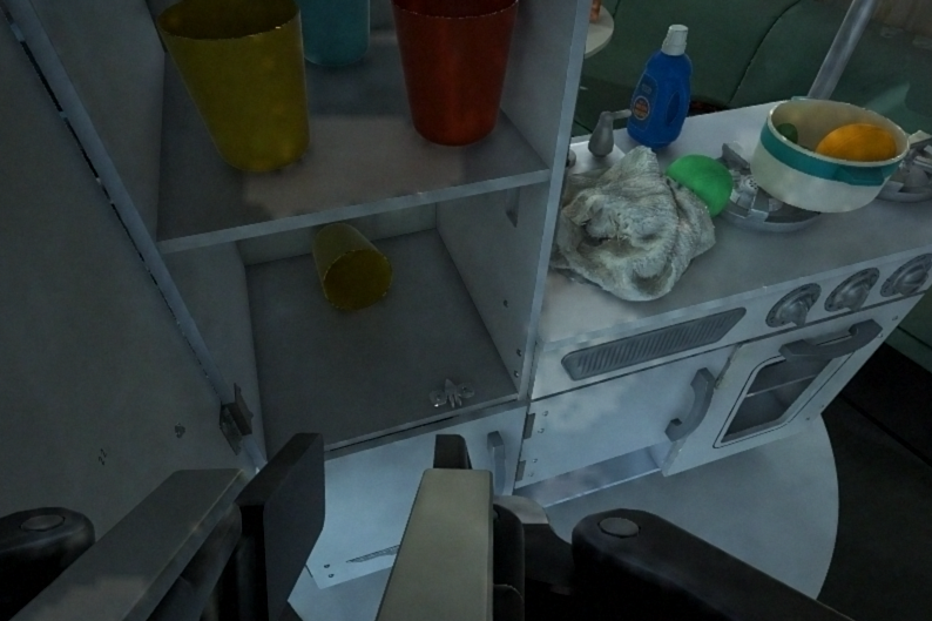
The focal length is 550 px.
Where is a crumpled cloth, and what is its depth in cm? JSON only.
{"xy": [636, 230], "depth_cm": 51.0}
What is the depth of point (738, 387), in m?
0.662
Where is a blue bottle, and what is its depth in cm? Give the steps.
Position in the image: (660, 102)
Opposite edges: (640, 78), (689, 94)
Size in the image = sqrt((689 - 640)**2 + (94 - 78)**2) = 52 px
Physical size ~ 6.0 cm
Depth = focal length * physical size / size in the image = 550 * 6.0 / 52 = 63.5 cm
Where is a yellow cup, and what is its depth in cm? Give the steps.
Position in the image: (242, 54)
Opposite edges: (186, 89), (304, 79)
Size in the image = sqrt((304 - 186)**2 + (89 - 79)**2) = 118 px
Physical size ~ 6.5 cm
Depth = focal length * physical size / size in the image = 550 * 6.5 / 118 = 30.3 cm
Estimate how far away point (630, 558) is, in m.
0.065
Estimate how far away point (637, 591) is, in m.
0.063
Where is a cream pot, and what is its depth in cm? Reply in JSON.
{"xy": [809, 179], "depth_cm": 51.8}
